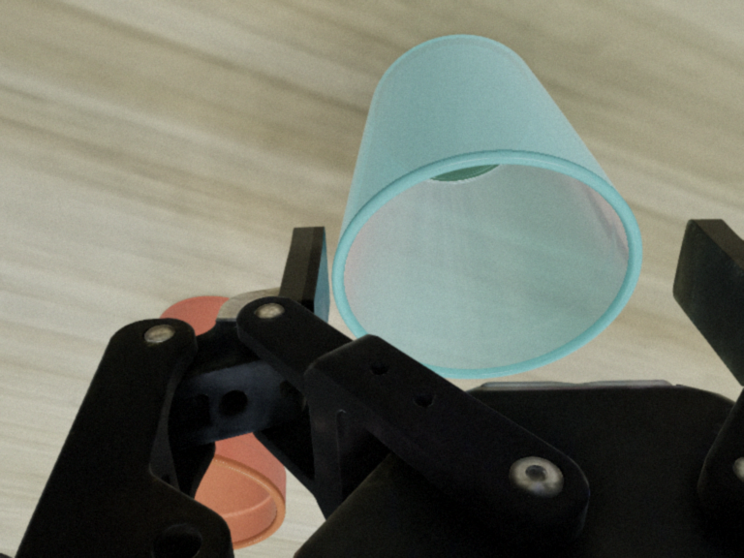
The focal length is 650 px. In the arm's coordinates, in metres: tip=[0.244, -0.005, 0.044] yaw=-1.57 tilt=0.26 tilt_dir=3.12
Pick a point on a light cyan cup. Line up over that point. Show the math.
Light cyan cup: pixel (499, 217)
Spot straight below the gripper: (466, 113)
Error right in the picture: about 0.011 m
Error up in the picture: about -0.027 m
Picture right, in the arm's axes = (cos(yaw), sin(yaw)) = (cos(-1.57), sin(-1.57)) = (0.001, -1.000)
Picture up, in the arm's axes = (-sin(yaw), cos(yaw)) = (1.000, 0.001)
Move = error right * picture right + error up * picture up = 0.011 * (0.001, -1.000) + (-0.027) * (1.000, 0.001) = (-0.027, -0.011) m
New position = tip + move = (0.244, -0.005) + (-0.027, -0.011) = (0.217, -0.016) m
Length of the move = sqrt((-0.027)^2 + (-0.011)^2) = 0.029 m
Already lined up (within 0.02 m)? 0.029 >= 0.02, so no
